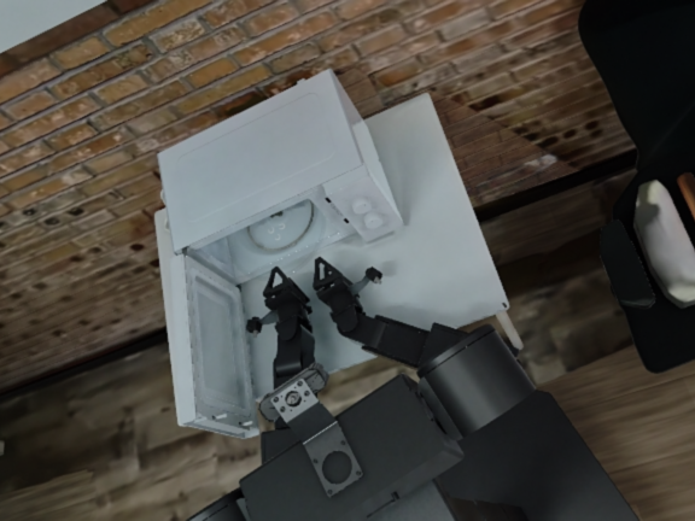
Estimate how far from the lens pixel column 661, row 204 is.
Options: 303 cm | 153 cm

153 cm

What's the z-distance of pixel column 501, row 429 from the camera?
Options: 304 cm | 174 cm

174 cm

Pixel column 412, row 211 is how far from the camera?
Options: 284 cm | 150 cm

150 cm

